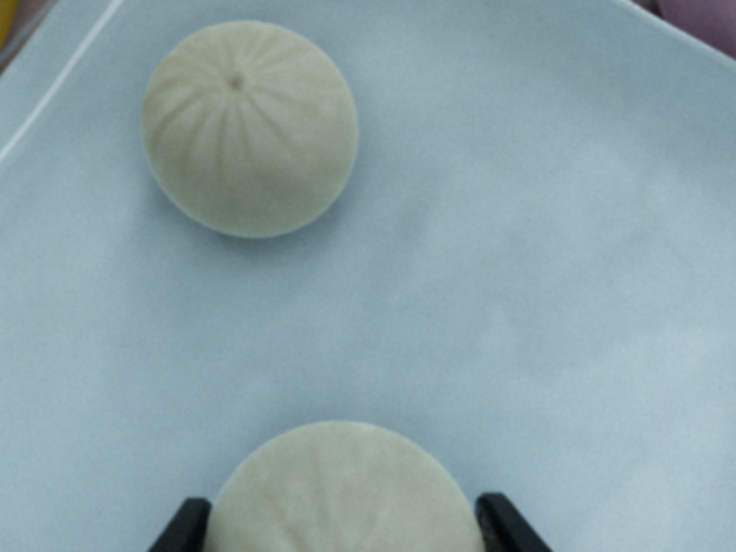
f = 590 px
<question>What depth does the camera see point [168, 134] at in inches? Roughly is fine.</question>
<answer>5 inches</answer>
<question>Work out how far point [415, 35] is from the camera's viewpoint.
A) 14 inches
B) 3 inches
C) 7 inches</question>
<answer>C) 7 inches</answer>
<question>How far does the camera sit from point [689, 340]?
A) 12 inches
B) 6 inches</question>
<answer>B) 6 inches</answer>
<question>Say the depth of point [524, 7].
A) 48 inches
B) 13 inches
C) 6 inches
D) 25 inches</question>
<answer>C) 6 inches</answer>
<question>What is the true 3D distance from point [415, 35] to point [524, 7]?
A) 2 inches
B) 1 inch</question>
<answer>B) 1 inch</answer>
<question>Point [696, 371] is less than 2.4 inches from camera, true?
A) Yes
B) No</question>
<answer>B) No</answer>
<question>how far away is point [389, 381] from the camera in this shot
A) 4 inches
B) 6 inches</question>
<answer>B) 6 inches</answer>
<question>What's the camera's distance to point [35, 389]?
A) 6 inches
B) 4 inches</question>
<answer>A) 6 inches</answer>
